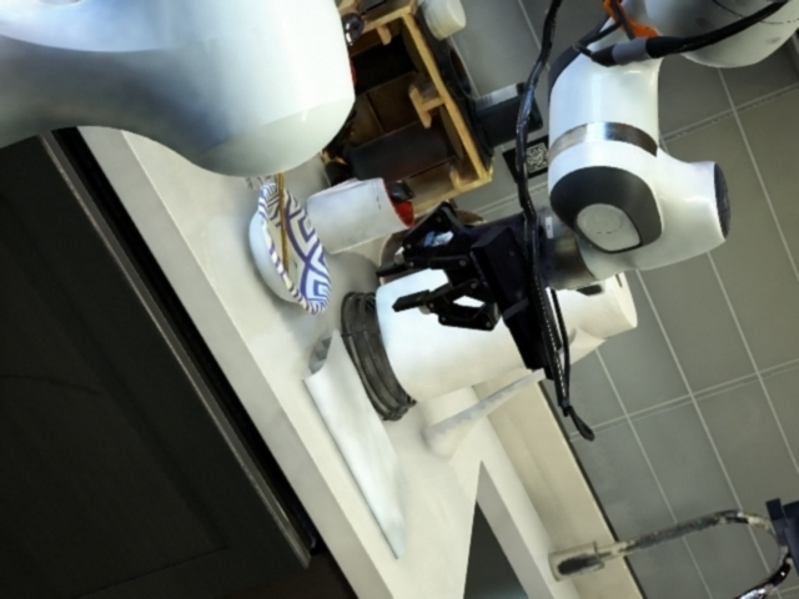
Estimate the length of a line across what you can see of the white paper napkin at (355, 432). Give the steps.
True size ≈ 24.7 cm
Edge pixels: (314, 343), (405, 539)
Apparent size = √((405 - 314)² + (539 - 343)²) = 216 px
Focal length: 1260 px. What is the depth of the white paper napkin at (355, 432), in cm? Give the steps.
Depth = focal length · true size / apparent size = 1260 · 24.7 / 216 = 144.1 cm
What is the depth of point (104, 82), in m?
0.637
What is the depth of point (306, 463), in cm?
131.8
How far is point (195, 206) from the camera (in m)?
1.263
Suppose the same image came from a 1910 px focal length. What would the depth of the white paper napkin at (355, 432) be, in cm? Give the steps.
Depth = focal length · true size / apparent size = 1910 · 24.7 / 216 = 218.4 cm
